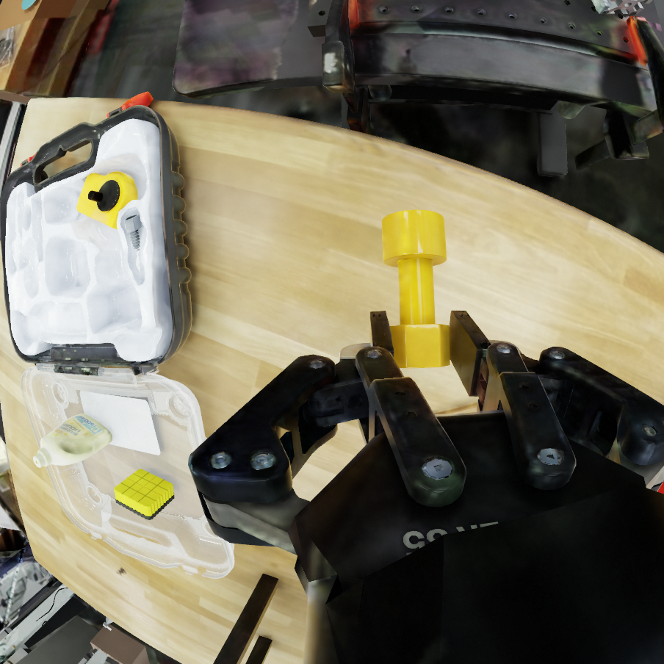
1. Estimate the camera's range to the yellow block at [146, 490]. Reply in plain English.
Its depth is about 35.6 cm.
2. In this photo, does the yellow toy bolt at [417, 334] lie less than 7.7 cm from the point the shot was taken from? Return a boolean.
false
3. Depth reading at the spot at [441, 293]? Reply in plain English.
Around 28.3 cm.
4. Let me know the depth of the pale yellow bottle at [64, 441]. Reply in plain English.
About 33.8 cm.
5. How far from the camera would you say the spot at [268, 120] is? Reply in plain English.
The camera is 28.5 cm from the spot at [268, 120].
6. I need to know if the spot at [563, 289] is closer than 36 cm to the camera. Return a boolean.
true
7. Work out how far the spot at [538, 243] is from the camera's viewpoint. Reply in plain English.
Estimated at 25.7 cm.
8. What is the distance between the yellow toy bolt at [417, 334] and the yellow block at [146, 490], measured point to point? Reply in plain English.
Around 35.2 cm.
